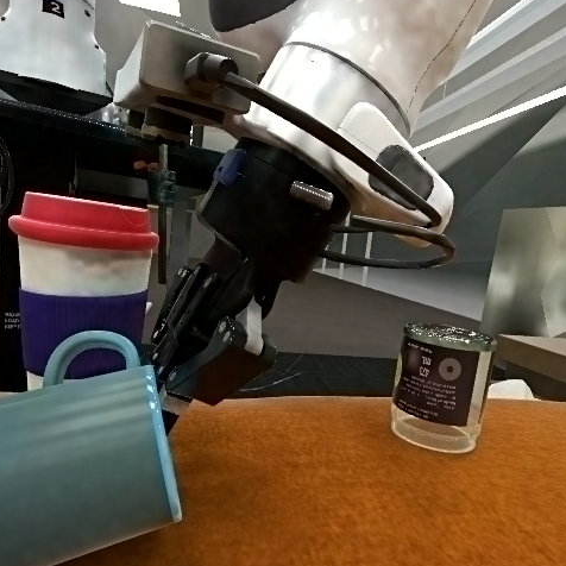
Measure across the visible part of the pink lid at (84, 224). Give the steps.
Physical span ≈ 3.1 cm
Edge pixels: (81, 247), (88, 199)
Span in the image = sqrt((88 - 81)^2 + (247 - 199)^2) = 49 px
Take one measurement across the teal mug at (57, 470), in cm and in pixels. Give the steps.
Physical span ≈ 7.8 cm
Edge pixels: (29, 390), (87, 553)
Span in the image = sqrt((87 - 29)^2 + (553 - 390)^2) = 173 px
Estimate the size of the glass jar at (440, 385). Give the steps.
Physical span ≈ 12.3 cm
Edge pixels: (429, 449), (452, 325)
Span in the image = sqrt((452 - 429)^2 + (449 - 325)^2) = 126 px
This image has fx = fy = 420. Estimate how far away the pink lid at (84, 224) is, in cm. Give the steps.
Distance from the camera = focal length * physical span / span in the image = 420 * 3.1 / 49 = 26.6 cm
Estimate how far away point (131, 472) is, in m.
0.180
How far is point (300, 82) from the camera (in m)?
0.202
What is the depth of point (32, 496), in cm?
16.8
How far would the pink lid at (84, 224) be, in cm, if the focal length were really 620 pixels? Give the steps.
Distance from the camera = focal length * physical span / span in the image = 620 * 3.1 / 49 = 39.2 cm
